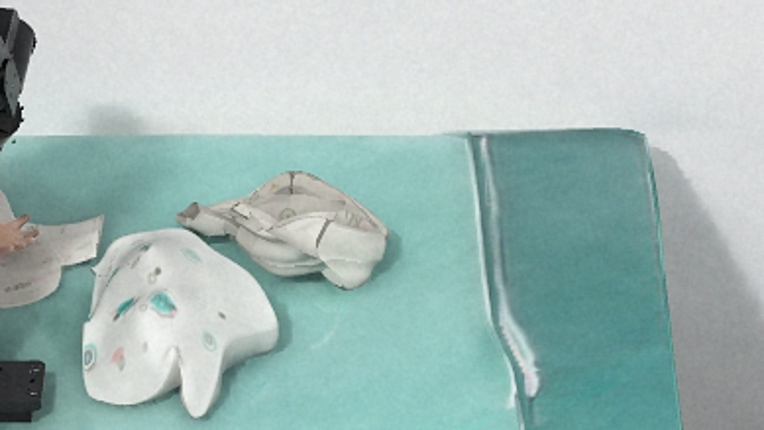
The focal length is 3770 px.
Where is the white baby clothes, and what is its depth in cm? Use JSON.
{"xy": [179, 303], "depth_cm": 334.9}
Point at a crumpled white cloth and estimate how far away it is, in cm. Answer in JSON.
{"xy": [285, 228], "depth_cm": 349.8}
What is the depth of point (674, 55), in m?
3.781
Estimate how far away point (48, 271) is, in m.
3.517
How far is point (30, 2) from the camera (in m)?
3.745
